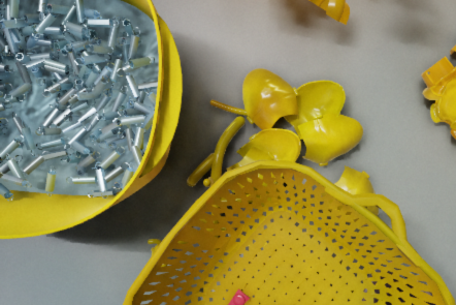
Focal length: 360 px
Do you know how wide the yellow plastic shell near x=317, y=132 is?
Approximately 4.1 centimeters.
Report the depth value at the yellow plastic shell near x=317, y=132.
Approximately 25.1 centimeters.
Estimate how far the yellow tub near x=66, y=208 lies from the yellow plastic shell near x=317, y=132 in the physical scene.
Approximately 16.7 centimeters.
